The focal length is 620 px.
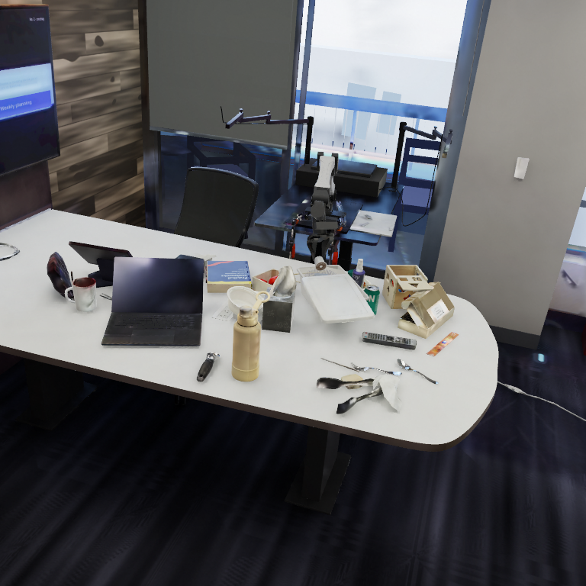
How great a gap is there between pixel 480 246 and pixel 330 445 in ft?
5.804

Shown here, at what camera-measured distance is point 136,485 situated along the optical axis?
2598mm

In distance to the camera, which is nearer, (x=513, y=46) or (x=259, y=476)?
(x=259, y=476)

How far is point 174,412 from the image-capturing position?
3.049 m

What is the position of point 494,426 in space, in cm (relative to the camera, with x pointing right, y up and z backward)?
(102.6, -68.1, -313.6)

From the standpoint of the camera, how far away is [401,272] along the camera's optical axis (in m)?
2.653

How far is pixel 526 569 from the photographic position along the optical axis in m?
2.362

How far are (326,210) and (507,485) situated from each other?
1.516 meters

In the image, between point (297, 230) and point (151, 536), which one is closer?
point (151, 536)

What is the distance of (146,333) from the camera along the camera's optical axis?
223.4 centimetres

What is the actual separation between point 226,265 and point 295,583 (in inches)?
51.60

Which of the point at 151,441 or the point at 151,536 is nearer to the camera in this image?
the point at 151,536

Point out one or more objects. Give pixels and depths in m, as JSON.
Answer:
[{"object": "laptop", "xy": [160, 316], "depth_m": 2.352}, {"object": "blue textbook", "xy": [224, 276], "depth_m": 2.636}, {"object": "brown cardboard box", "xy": [436, 301], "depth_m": 2.480}, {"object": "tissue box", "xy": [281, 313], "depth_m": 2.308}, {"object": "crumpled tissue", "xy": [389, 384], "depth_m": 2.024}, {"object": "black remote", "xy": [378, 338], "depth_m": 2.308}]

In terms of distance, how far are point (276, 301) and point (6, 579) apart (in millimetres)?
1361

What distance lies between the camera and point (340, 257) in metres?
3.877

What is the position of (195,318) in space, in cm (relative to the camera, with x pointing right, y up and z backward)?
(-37.2, -9.8, -235.8)

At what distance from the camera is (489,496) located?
2.695 m

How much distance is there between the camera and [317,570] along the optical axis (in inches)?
90.12
